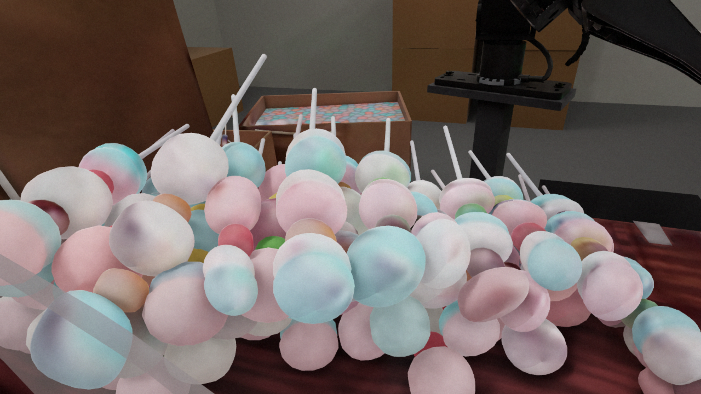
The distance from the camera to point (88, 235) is 6 in.
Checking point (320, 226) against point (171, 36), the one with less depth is point (320, 226).
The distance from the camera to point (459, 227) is 6 in.
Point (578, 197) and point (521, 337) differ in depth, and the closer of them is point (521, 337).
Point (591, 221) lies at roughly 8 in from the camera.
